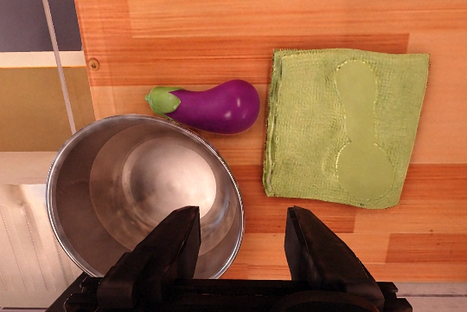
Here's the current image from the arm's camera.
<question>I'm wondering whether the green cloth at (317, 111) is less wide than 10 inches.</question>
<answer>Yes</answer>
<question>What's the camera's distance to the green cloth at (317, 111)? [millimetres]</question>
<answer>Approximately 154 millimetres.</answer>
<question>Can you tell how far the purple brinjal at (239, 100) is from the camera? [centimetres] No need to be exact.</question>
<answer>Somewhere near 14 centimetres.</answer>
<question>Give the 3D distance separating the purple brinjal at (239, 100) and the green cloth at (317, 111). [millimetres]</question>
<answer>~55 millimetres</answer>
